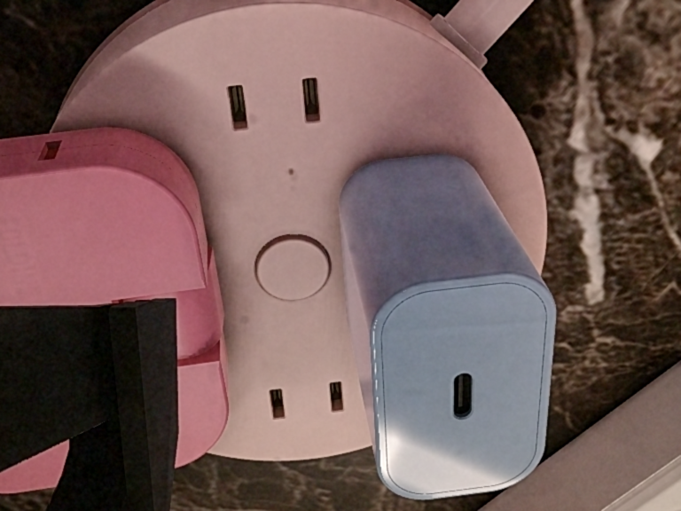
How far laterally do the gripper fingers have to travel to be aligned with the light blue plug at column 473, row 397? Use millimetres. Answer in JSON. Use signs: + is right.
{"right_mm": 10}

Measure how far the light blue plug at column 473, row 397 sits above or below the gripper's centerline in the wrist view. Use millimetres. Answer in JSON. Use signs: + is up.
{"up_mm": -21}

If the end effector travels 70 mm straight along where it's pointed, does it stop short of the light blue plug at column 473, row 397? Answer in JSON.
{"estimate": false}

